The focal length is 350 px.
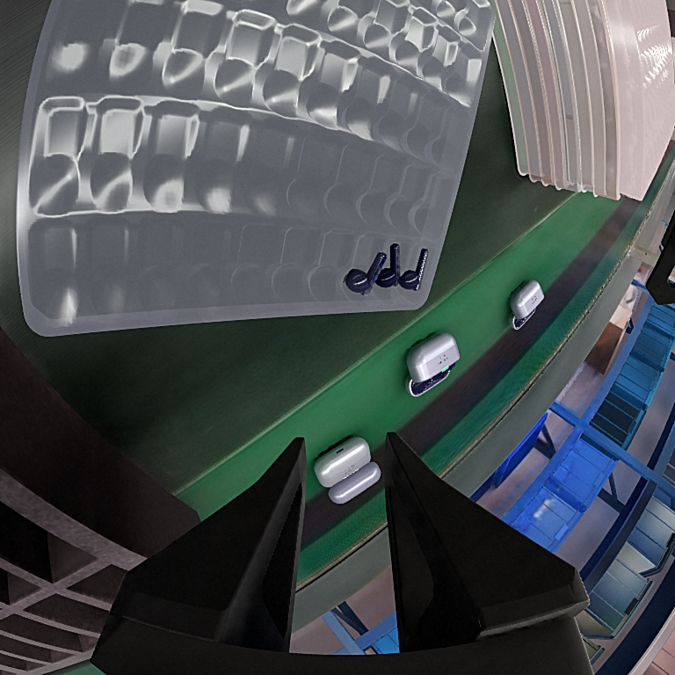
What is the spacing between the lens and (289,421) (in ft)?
0.904

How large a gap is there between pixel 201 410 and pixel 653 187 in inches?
65.50

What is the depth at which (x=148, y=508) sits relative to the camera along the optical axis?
17.7 cm

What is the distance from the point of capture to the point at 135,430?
19.1 cm

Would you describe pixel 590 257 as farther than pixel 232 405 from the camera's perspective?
Yes

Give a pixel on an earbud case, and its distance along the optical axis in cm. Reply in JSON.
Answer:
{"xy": [435, 359], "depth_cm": 31.3}

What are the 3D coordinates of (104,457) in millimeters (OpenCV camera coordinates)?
(-138, 71, 165)

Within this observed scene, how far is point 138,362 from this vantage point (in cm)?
17.4

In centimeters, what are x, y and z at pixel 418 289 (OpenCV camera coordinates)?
(6.0, -3.5, 24.9)

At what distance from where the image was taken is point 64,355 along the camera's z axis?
5.71 inches

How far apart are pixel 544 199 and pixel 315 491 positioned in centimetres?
43.6

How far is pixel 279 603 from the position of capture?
0.075 metres

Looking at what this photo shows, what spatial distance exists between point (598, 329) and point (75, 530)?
1.361m

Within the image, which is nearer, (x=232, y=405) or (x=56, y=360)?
(x=56, y=360)

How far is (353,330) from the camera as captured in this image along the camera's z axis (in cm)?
26.3

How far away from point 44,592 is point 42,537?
33mm

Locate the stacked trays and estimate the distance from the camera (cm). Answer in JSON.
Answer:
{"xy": [604, 68], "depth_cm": 14.4}

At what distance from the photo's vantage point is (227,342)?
0.204m

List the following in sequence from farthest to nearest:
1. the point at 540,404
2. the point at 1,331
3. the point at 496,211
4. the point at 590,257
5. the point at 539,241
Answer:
the point at 540,404, the point at 590,257, the point at 539,241, the point at 496,211, the point at 1,331
